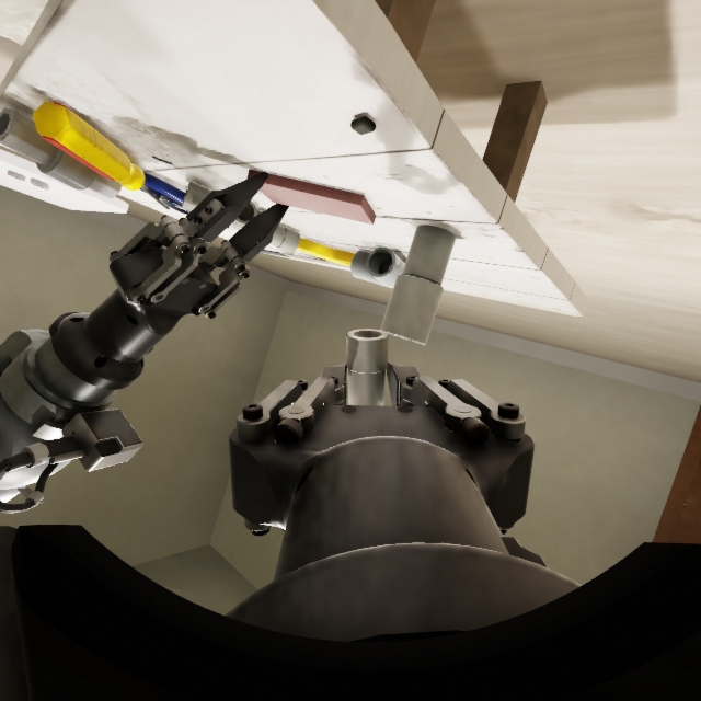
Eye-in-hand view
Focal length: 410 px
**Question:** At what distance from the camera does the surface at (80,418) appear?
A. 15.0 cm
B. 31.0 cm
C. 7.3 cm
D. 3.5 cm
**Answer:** B

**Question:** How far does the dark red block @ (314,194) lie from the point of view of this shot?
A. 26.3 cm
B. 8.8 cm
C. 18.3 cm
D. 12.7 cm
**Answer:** A

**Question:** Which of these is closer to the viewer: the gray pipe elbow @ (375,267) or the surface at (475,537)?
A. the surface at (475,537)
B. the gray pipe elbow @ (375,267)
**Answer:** A

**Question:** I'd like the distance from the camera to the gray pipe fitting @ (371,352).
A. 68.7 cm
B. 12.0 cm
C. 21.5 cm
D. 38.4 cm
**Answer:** C

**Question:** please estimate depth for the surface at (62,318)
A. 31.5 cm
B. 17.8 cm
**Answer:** A

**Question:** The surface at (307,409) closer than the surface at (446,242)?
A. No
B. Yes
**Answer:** B

